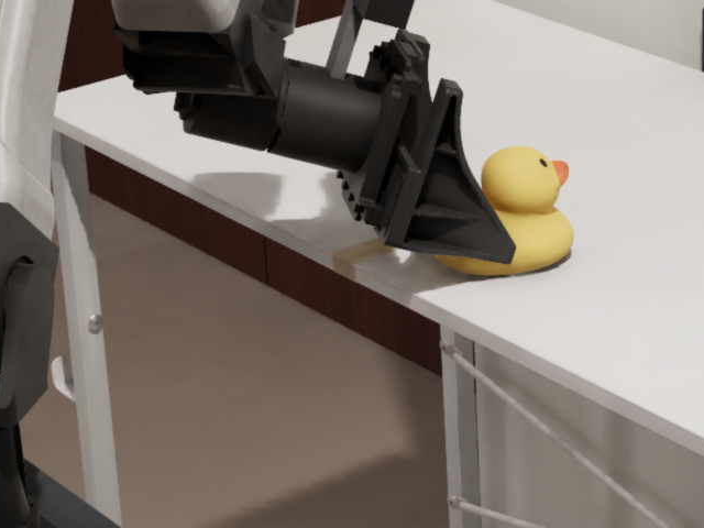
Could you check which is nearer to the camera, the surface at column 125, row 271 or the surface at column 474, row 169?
surface at column 474, row 169
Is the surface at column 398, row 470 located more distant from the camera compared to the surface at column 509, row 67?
yes
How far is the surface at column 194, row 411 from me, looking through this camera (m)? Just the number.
3.02
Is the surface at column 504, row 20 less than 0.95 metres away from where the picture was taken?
no
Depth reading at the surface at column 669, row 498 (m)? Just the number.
1.98
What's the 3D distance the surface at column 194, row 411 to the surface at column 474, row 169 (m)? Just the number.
1.44
